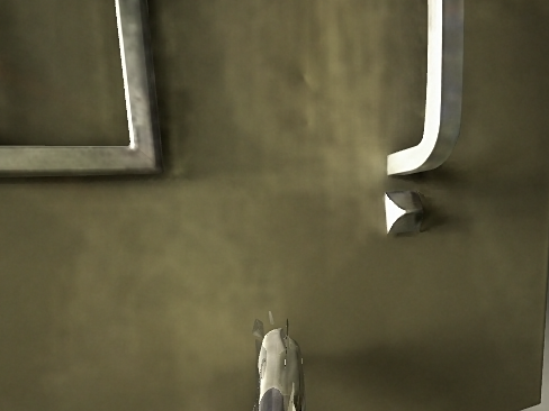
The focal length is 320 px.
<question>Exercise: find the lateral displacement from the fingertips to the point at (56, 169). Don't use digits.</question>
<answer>left: sixty-six millimetres</answer>
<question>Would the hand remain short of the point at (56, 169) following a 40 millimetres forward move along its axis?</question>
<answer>no</answer>
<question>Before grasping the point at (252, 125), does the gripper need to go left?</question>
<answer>yes</answer>
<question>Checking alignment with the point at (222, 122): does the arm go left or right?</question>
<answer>left</answer>
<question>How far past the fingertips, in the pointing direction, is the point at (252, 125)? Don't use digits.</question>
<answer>forty-seven millimetres</answer>
